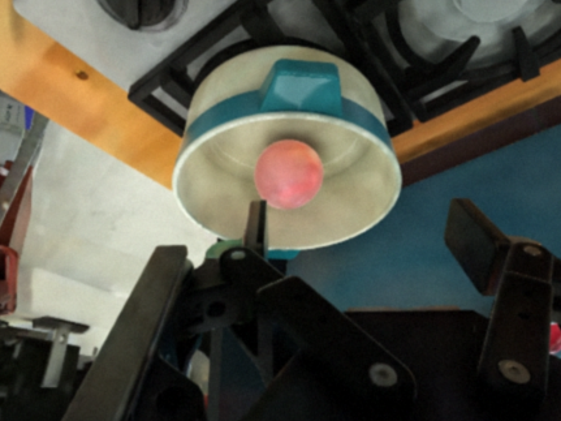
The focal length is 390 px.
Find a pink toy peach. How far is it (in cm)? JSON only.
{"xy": [283, 174], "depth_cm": 23.5}
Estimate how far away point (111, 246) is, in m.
1.63
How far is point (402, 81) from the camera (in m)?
0.24
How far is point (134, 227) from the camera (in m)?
1.51
